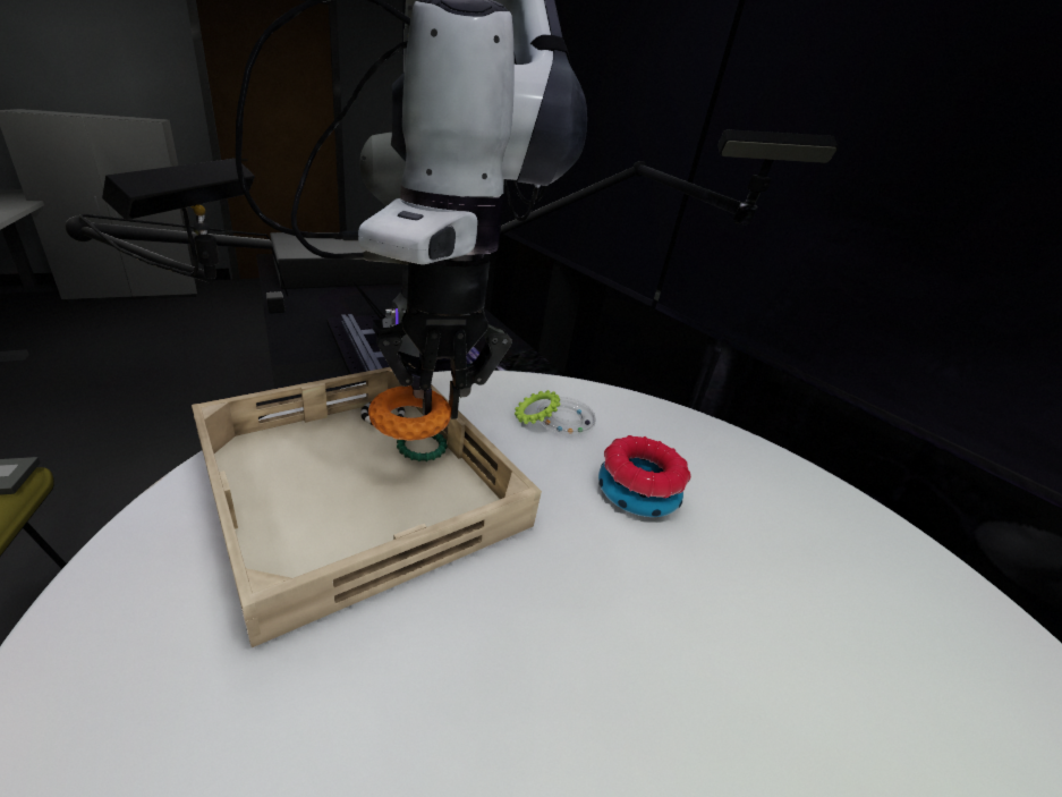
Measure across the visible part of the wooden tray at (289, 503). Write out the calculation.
Real size ≈ 28.4 cm
Edges: (221, 526), (505, 455)
Size in pixels = √((505 - 221)² + (526 - 455)²) = 293 px
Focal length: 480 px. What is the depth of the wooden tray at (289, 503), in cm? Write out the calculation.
Depth = focal length · real size / size in pixels = 480 · 28.4 / 293 = 46.5 cm
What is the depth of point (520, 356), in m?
1.132
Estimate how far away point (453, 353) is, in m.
0.483
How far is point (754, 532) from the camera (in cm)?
53.9
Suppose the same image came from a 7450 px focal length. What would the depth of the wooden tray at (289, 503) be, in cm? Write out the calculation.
Depth = focal length · real size / size in pixels = 7450 · 28.4 / 293 = 722.1 cm
